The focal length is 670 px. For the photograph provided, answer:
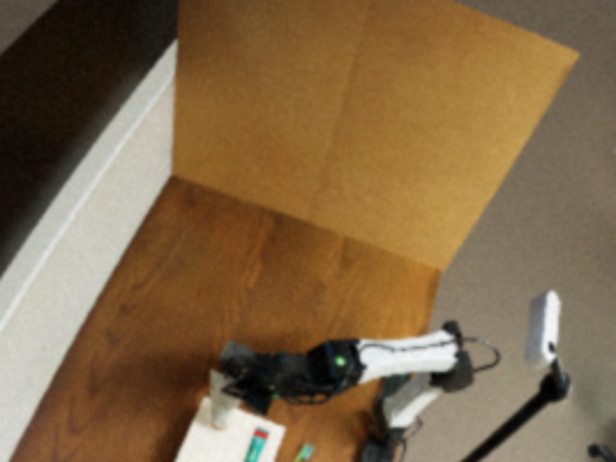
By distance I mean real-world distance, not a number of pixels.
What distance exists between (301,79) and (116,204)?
1.714 feet

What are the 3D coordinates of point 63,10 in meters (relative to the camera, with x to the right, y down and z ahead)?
(-0.415, -0.385, 1.066)

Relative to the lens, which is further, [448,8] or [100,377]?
[100,377]

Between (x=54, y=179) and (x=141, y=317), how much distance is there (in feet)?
1.548

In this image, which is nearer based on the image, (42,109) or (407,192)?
(42,109)

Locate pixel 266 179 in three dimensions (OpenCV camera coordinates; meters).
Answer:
(-0.112, -0.141, 1.820)

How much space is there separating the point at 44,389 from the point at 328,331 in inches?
28.04

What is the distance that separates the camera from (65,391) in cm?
144.8

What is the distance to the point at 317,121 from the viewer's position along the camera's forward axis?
1623 millimetres

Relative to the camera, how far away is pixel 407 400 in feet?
4.295

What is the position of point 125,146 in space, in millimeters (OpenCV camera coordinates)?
(-413, -195, 1487)

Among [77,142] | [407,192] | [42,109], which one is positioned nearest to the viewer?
[42,109]

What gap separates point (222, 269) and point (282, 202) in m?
0.266

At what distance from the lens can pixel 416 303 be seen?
1.792m

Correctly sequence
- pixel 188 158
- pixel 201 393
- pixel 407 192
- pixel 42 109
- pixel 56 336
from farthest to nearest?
1. pixel 188 158
2. pixel 407 192
3. pixel 201 393
4. pixel 56 336
5. pixel 42 109

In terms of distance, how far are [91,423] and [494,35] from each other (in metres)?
1.209

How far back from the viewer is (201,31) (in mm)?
1519

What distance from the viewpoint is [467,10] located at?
129.2cm

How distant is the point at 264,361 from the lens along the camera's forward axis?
3.544 feet

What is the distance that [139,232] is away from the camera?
5.802ft

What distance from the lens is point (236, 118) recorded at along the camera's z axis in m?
1.692

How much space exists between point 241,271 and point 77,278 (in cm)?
45.9

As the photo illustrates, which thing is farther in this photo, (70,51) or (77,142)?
(77,142)
